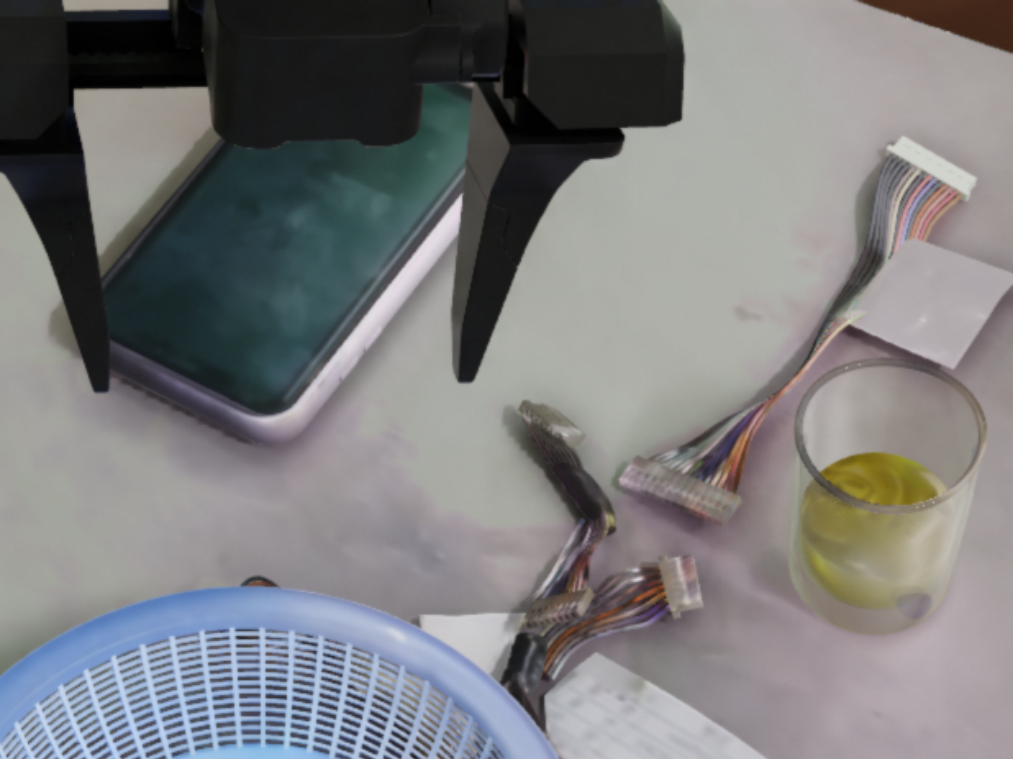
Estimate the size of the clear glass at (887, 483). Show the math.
Actual size ≈ 8.3 cm
Edges: (882, 634), (893, 357)
Size in the image = √((893 − 882)² + (634 − 357)²) = 277 px
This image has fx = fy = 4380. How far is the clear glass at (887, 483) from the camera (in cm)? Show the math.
Distance = focal length × actual size ÷ size in the image = 4380 × 8.3 ÷ 277 = 131.2 cm
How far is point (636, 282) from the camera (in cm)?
138.3
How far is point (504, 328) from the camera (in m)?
1.37
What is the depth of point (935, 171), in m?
1.41
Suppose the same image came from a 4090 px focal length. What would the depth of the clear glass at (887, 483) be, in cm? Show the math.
Distance = focal length × actual size ÷ size in the image = 4090 × 8.3 ÷ 277 = 122.6 cm
